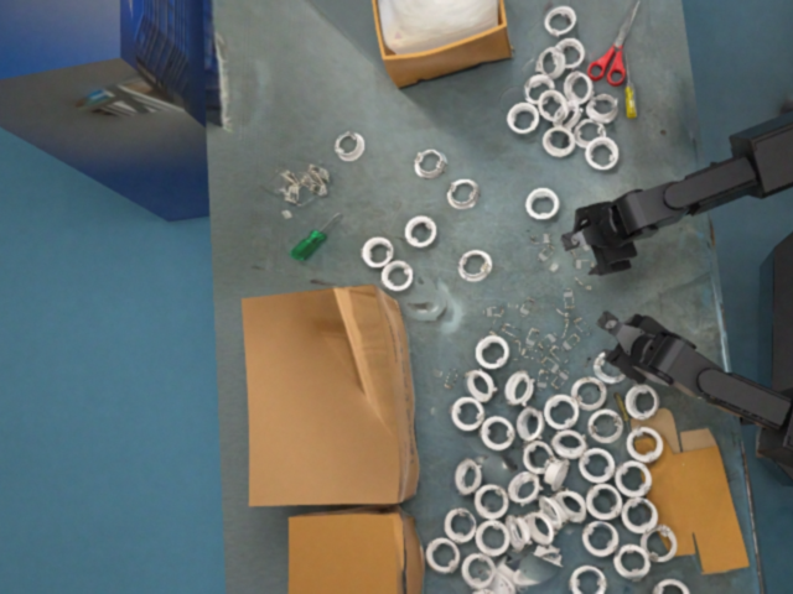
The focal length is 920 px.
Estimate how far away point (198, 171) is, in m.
2.37
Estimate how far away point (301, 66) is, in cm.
194.6
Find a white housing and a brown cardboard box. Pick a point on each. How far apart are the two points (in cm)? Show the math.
White housing: pixel (632, 396), depth ≈ 166.5 cm
Brown cardboard box: pixel (341, 344), depth ≈ 161.9 cm
Gap across the image ≈ 53.1 cm
Depth gap = 166.5 - 161.9 = 4.6 cm
Total distance = sqrt(gap across the image^2 + depth gap^2) = sqrt(53.1^2 + 4.6^2) = 53.3 cm
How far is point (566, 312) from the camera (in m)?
1.73
